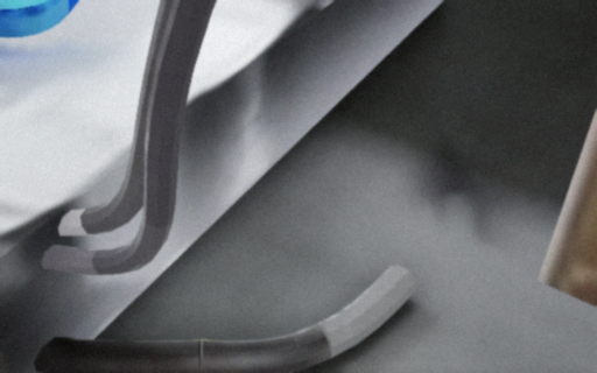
Of the spot at (22, 68) and the spot at (33, 271), the lower depth value goes to the spot at (33, 271).
Of the grey cable at (173, 63) and the spot at (188, 357), the lower depth value goes to the grey cable at (173, 63).
Of the spot at (398, 300) and the spot at (371, 60), the lower depth value goes to the spot at (398, 300).
Of the spot at (157, 43) and the spot at (125, 149), the lower depth value goes to the spot at (157, 43).
The 3D distance between the spot at (33, 271) and the spot at (188, 357) comes to 49 millimeters.
A straight line from the grey cable at (173, 63) to the spot at (157, 43) would be 10 millimeters long.
